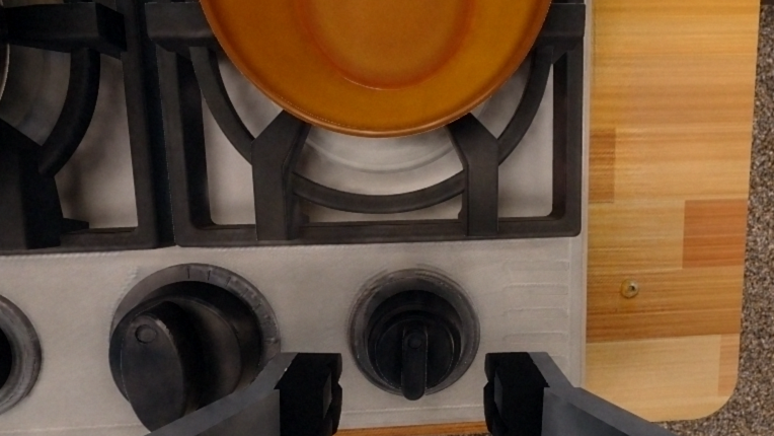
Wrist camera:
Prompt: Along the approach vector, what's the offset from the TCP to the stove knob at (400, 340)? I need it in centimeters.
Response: About 2.8 cm along the axis.

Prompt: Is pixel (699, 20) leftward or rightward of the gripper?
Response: Right for pixel (699, 20).

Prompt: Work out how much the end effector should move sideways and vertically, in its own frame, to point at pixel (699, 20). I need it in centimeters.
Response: It's 11.3 cm right and 11.1 cm up.

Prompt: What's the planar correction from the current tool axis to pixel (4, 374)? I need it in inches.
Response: Go 5.6 in left and 0.7 in down.

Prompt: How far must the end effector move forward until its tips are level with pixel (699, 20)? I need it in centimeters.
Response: Approx. 5.5 cm.

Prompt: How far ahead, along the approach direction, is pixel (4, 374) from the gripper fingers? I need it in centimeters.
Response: 3.9 cm along the approach axis.

